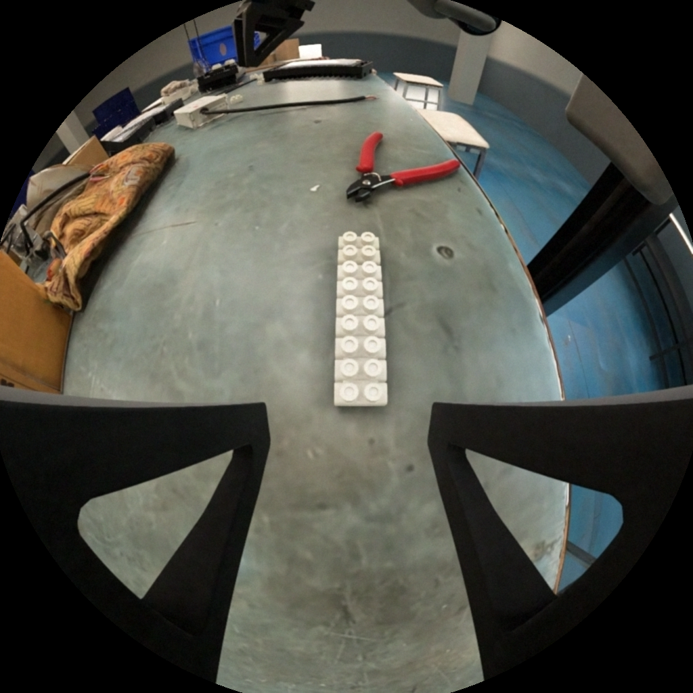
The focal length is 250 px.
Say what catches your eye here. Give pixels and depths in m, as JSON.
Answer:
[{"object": "white led driver box", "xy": [194, 111], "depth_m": 0.227}, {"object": "white plastic connector strip", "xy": [352, 365], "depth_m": 0.111}, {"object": "red handled pliers", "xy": [367, 154], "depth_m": 0.173}, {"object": "patterned cloth bag", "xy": [109, 210], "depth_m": 0.153}]

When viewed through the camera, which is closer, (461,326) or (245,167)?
(461,326)

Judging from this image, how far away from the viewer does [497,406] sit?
37 millimetres

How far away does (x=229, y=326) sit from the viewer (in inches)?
5.21

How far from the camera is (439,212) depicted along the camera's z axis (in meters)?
0.163

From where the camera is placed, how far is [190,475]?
4.12 inches

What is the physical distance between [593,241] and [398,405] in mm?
455

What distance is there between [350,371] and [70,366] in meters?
0.250

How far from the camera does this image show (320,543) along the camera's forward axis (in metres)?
0.095

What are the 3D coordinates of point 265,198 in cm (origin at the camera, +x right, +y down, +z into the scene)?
(-6.5, -11.9, 16.8)

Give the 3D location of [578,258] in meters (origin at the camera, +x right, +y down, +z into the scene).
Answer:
(0.413, -0.156, 0.287)

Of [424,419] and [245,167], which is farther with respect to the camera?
[245,167]

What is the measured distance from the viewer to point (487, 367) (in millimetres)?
124

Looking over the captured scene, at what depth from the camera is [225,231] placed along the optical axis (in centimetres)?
15.7

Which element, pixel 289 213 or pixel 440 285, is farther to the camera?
pixel 289 213

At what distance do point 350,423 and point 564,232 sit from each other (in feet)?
1.682

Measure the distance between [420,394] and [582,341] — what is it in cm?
164.1

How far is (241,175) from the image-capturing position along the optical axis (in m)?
0.183
